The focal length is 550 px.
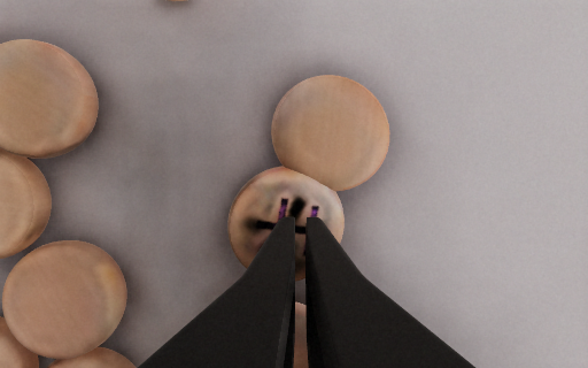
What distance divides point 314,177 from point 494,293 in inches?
2.19

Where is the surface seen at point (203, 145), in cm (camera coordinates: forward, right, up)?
(13.5, -2.2, 0.9)

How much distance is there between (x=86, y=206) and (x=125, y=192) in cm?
1.0

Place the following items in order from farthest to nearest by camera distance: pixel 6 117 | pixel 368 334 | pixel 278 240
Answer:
1. pixel 6 117
2. pixel 278 240
3. pixel 368 334

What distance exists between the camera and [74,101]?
0.12 metres

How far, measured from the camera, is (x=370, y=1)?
134 millimetres

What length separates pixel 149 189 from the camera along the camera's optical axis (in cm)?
13.5

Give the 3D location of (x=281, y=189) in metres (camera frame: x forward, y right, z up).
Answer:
(0.125, -0.003, -0.001)

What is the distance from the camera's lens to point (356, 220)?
136mm

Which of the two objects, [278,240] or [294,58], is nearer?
[278,240]

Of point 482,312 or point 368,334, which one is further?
point 482,312

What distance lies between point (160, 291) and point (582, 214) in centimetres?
10.7

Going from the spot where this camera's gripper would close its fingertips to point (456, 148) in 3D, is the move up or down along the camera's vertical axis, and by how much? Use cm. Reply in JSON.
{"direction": "up", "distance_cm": 2.1}

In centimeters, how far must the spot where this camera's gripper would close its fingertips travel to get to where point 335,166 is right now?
1.8

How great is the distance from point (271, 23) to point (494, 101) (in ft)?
0.19

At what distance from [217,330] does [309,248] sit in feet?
0.11

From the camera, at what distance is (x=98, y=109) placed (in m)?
0.13

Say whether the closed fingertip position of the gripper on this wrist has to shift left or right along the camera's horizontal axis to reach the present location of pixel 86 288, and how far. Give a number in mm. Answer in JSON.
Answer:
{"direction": "left", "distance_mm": 49}

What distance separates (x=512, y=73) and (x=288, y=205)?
0.06 metres

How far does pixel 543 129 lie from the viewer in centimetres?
13.6

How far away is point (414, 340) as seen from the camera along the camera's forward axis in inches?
2.62

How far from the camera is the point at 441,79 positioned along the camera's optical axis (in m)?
0.14

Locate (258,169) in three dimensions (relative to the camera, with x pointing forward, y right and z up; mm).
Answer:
(136, -9, 4)

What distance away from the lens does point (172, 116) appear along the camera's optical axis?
0.14 metres

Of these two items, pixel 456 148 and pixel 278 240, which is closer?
pixel 278 240

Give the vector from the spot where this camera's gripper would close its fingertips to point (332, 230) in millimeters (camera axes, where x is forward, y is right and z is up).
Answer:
(2, 7, 2)

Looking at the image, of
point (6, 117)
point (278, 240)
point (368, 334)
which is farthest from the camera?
point (6, 117)
